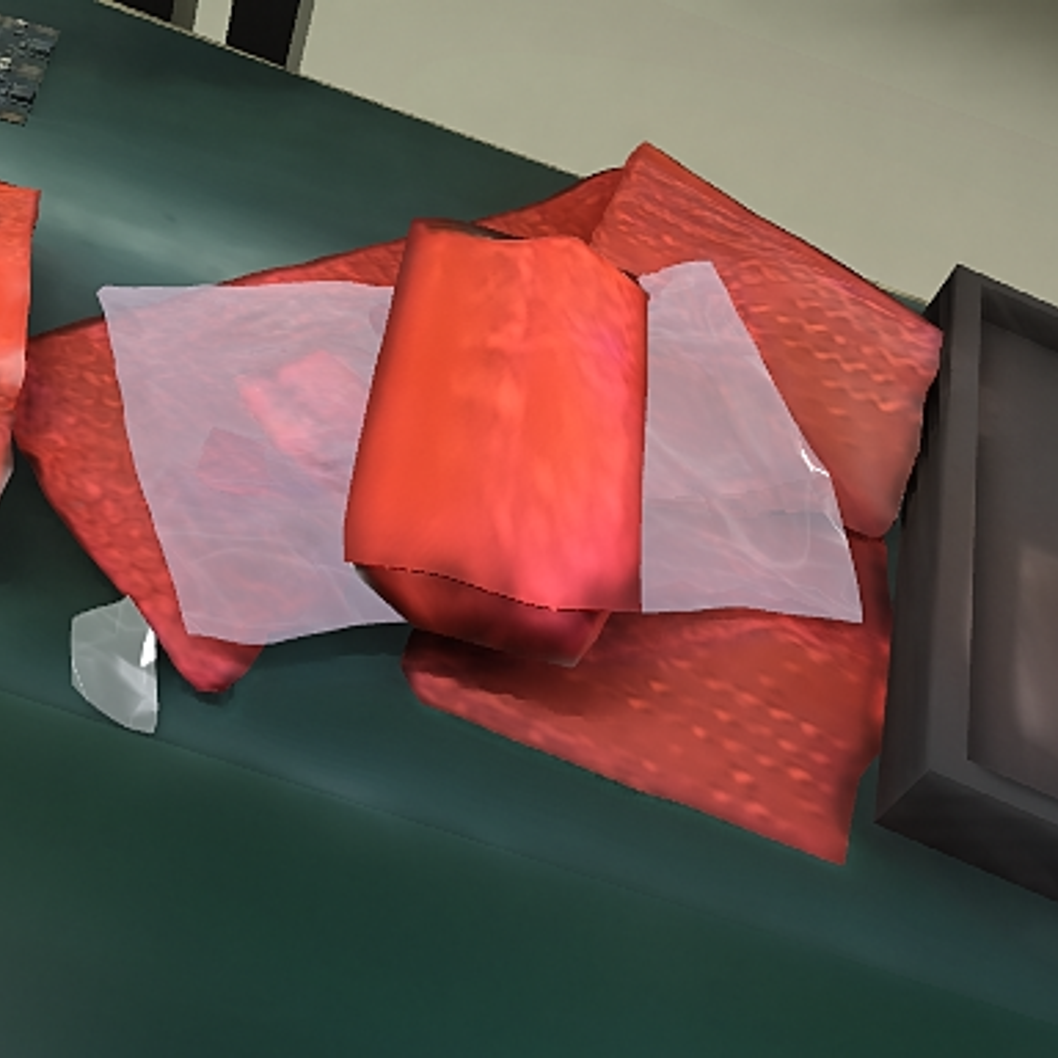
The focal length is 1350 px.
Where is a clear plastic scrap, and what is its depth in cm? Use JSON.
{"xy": [111, 668], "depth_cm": 36.4}
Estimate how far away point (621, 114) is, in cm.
227.3
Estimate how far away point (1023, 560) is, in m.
0.496
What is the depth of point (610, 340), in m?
0.463
